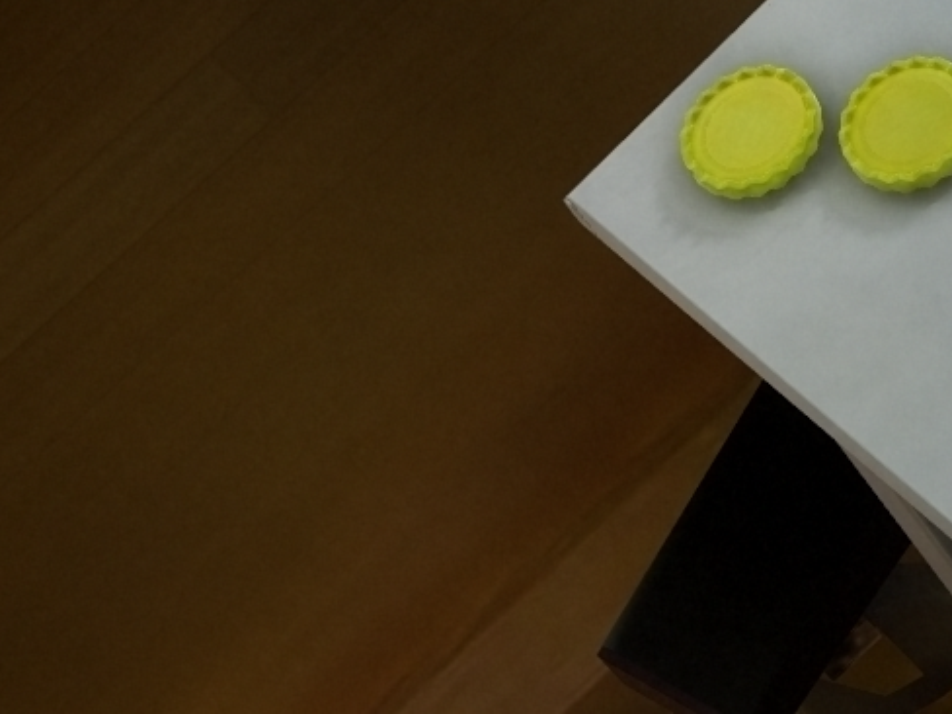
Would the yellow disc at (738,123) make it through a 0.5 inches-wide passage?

no

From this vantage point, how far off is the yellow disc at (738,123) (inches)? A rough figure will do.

about 35 inches

